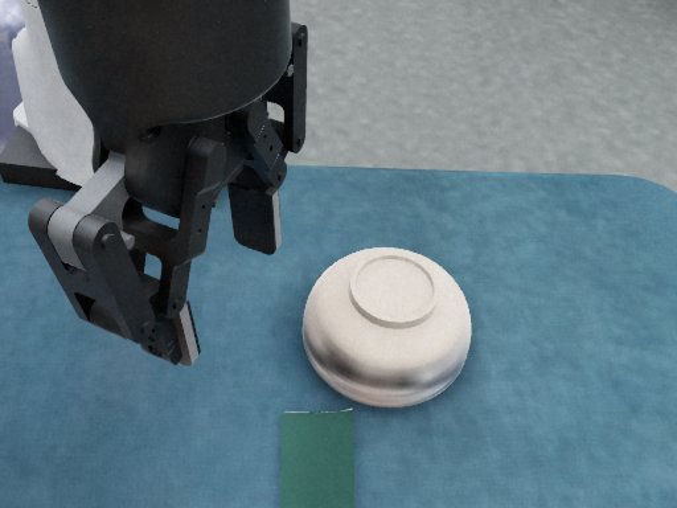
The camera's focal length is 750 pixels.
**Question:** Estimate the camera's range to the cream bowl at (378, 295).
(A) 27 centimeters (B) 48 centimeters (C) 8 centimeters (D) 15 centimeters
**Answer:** B

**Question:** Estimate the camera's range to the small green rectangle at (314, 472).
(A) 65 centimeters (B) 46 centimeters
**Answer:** B

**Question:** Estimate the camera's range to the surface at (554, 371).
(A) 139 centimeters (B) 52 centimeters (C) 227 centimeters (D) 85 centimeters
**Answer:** B

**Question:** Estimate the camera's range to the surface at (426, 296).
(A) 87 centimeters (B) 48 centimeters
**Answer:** B

